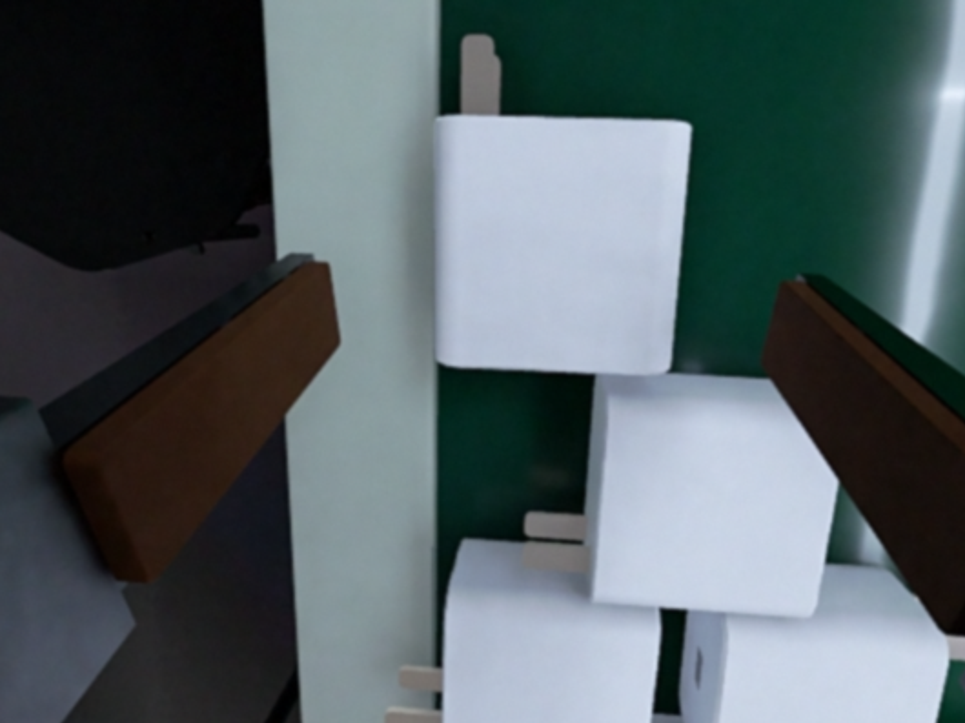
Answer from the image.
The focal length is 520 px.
wrist-cam vertical offset from the tool axis to the white charger located at (594, 208): 1.1 centimetres up.
fingertip proximity winner the spot at pixel (505, 170) vs the spot at pixel (820, 501): The spot at pixel (505, 170).
forward gap from the gripper tips along the gripper's axis to the white charger located at (594, 208): 2.4 centimetres.
lateral correction for the spot at pixel (456, 250): Left.
